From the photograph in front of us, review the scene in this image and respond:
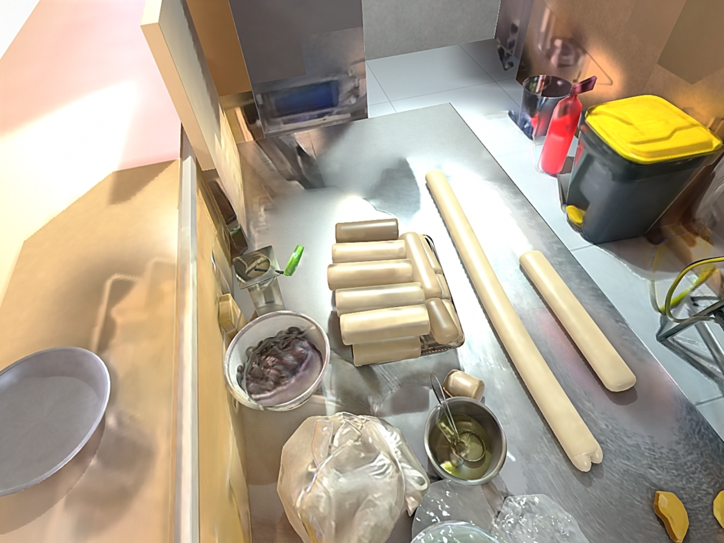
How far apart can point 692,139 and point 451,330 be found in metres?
1.543

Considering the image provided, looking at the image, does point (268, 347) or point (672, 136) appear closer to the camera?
point (268, 347)

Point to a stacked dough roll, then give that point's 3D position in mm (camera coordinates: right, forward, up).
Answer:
(379, 327), at (31, 738, -99)

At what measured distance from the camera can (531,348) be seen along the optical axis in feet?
2.611

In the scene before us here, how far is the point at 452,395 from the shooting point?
754 mm

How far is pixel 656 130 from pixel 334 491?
185.8 cm

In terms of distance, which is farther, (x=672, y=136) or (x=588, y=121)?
(x=588, y=121)

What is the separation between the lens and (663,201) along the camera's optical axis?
1835 millimetres

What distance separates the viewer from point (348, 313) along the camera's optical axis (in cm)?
77.2

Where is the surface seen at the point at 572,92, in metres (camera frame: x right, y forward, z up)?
(1.043, 2.059, 0.886)

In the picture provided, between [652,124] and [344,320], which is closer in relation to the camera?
[344,320]

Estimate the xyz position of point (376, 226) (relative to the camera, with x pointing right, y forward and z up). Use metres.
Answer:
(0.031, 0.888, 0.096)

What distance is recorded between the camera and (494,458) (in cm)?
67.1

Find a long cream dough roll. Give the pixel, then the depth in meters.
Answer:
(526,352), 0.791 meters

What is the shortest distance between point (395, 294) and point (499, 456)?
0.314 m

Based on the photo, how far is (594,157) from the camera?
1839 millimetres

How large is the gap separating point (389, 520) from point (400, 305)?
0.344 metres

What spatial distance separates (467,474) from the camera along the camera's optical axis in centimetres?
67.1

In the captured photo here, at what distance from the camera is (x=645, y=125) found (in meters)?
1.692
